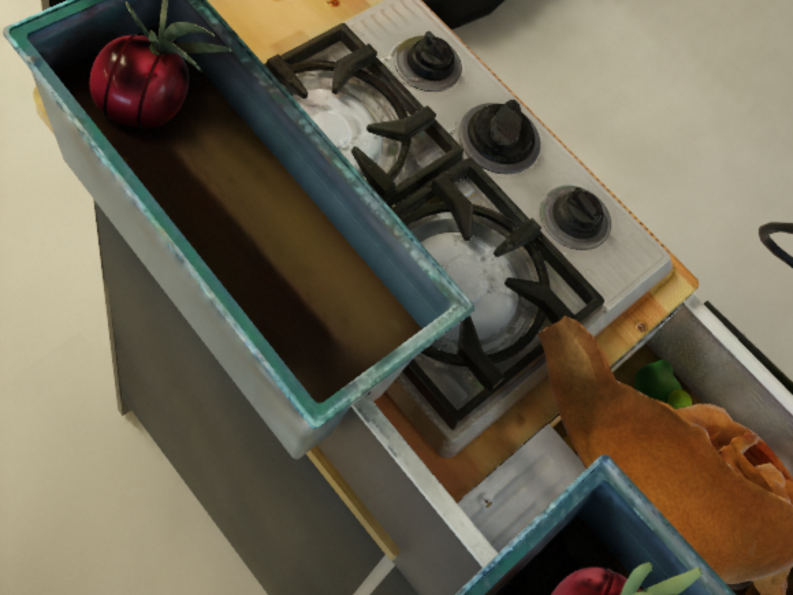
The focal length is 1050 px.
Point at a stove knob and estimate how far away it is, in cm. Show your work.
Pixel: (432, 54)
Edge pixels: (415, 42), (449, 76)
Apparent size = sqrt((449 - 415)**2 + (76 - 42)**2) = 48 px
Physical size ~ 3.6 cm
Distance from the camera = focal length * physical size / apparent size = 1050 * 3.6 / 48 = 78.8 cm
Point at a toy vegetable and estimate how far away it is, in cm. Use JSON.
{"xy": [129, 74], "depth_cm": 54.6}
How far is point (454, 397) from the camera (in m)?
0.650
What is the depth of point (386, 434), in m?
0.538
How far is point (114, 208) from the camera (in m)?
0.590
